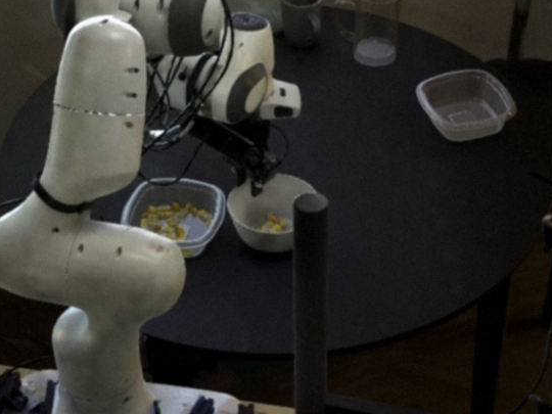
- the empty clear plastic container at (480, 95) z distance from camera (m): 2.52
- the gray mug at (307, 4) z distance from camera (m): 2.69
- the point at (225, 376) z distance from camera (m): 2.95
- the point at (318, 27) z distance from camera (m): 2.60
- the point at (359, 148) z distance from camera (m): 2.42
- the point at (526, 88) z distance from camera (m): 3.04
